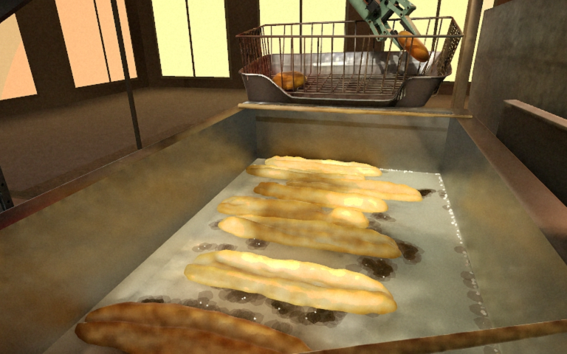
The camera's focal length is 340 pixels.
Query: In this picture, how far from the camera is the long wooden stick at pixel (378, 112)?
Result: About 71.1 cm.
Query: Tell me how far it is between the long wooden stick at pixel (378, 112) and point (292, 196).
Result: About 25.0 cm.
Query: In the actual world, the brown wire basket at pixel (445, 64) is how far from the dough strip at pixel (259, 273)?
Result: About 62.8 cm.
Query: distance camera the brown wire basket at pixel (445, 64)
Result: About 76.5 cm.
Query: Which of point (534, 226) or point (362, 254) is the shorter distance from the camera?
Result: Point (534, 226).
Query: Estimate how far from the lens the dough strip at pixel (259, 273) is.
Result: About 45.1 cm.
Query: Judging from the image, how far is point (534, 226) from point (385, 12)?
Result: About 63.9 cm.
